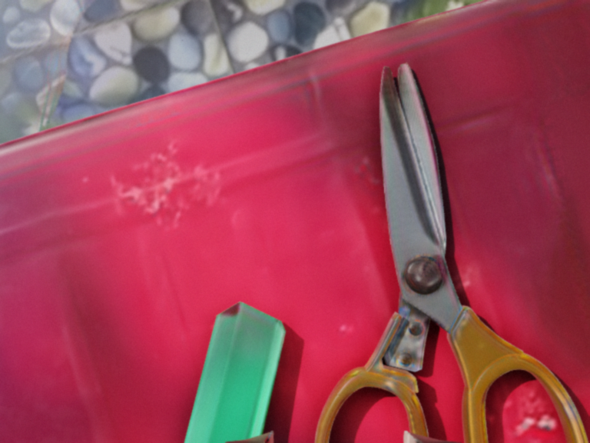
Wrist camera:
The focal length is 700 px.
[request] For the scissors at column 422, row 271, what's the left/right correction for the gripper?
(A) 0.033 m right
(B) 0.033 m left
[reply] (A) 0.033 m right
[request] Where does the long green strip sit, left or right, with respect to the gripper?
(A) left
(B) right
[reply] (A) left
[request] Determine the vertical component, in the gripper camera image, of pixel column 319, row 241's offset from the gripper's pointing line.
(A) 0.063 m up
(B) 0.063 m down
[reply] (A) 0.063 m up
[request] Would the gripper have to move left or right to meet pixel column 87, row 349?
(A) left
(B) right
[reply] (A) left
[request] Should the TCP slide left or right to align with pixel column 416, row 281?
(A) left
(B) right
[reply] (B) right
[request] What is the depth gap between the gripper fingertips and the long green strip, along the approach direction only?
(A) 0.017 m
(B) 0.043 m
(C) 0.027 m
[reply] (B) 0.043 m
